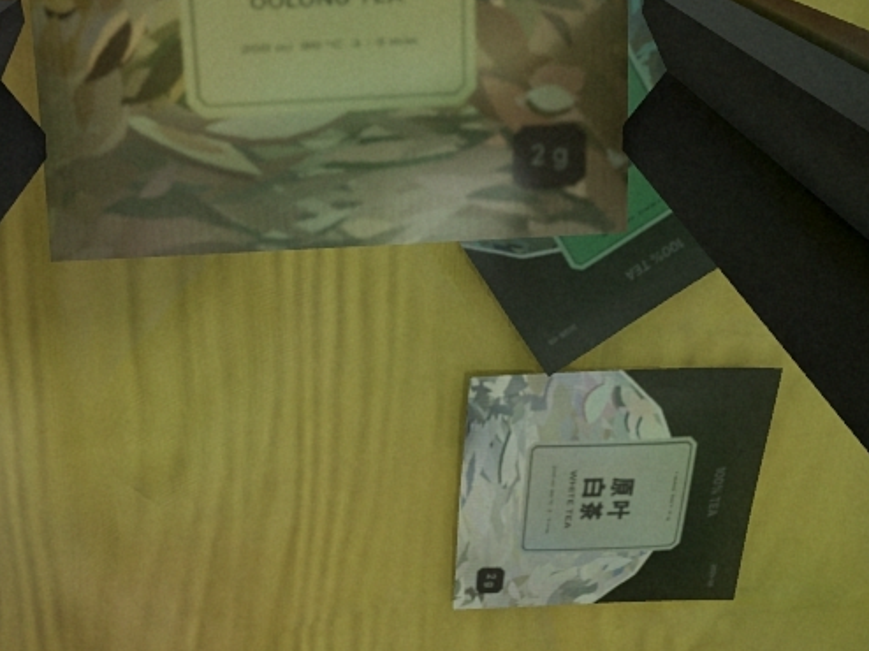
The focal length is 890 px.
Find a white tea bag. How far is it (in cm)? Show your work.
Position in the image: (600, 467)
Opposite edges: (461, 492), (758, 481)
Size in pixels = √((758 − 461)² + (492 − 481)²) = 297 px
True size ≈ 8.7 cm
Distance = focal length × true size ÷ size in pixels = 890 × 8.7 ÷ 297 = 26.1 cm
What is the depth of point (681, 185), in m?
0.099
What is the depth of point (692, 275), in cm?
23.4
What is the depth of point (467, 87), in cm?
11.6
